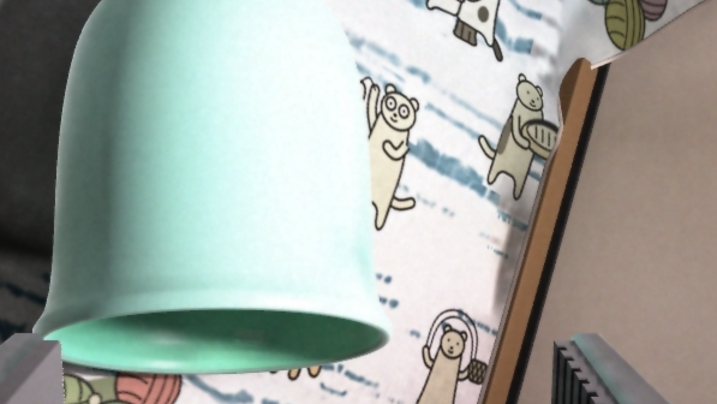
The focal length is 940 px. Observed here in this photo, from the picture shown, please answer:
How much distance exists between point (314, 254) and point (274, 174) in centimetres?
1.9

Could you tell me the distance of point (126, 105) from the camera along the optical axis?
210 millimetres

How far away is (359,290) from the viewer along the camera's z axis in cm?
21.5

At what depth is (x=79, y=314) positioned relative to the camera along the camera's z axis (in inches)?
7.70

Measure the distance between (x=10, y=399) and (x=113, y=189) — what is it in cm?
9.0

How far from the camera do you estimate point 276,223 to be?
8.00 inches

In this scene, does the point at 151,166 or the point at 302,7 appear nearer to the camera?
the point at 151,166

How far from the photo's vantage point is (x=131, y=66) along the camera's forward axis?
21.3 centimetres

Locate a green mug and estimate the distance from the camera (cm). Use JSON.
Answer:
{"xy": [205, 148], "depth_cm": 20.3}

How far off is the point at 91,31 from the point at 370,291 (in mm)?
92

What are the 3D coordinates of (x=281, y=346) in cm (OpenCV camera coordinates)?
(-2.2, 4.2, 27.2)

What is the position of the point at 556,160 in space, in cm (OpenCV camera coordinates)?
(8.3, -1.7, 39.7)

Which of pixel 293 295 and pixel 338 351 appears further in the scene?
pixel 338 351

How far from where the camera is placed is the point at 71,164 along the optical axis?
0.22m

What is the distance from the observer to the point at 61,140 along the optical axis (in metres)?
0.23

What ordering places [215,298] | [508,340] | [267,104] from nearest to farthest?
[215,298] → [267,104] → [508,340]

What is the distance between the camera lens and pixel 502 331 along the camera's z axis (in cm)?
38.2

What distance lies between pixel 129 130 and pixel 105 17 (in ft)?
0.12
